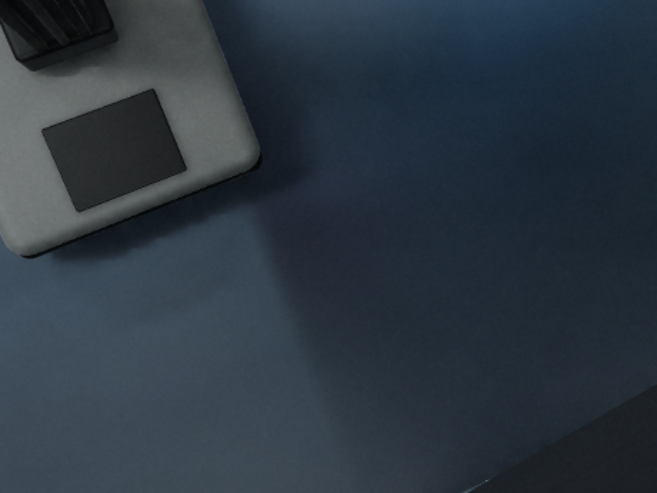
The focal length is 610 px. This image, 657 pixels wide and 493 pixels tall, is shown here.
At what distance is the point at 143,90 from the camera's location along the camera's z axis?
1025mm

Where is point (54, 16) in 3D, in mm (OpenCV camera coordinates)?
(-380, -319, 821)

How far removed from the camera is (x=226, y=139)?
1.063 meters

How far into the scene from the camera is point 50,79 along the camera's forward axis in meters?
0.990

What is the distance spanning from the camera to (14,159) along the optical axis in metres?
0.988

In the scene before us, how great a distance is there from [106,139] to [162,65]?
0.159m

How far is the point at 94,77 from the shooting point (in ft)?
3.299

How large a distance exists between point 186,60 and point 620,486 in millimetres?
877

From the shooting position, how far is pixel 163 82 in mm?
1031

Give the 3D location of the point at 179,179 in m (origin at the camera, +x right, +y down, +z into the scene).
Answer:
(-0.263, -0.118, 1.053)

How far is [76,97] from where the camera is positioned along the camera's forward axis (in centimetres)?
100.2

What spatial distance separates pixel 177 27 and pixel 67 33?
0.190 metres

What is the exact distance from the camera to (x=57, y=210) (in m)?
1.011

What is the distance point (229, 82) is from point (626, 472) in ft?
2.745

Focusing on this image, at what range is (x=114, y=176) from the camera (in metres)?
1.020

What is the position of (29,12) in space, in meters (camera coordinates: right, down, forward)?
(-0.391, -0.306, 0.770)

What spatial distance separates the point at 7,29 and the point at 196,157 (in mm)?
347

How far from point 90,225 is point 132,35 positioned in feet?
1.086
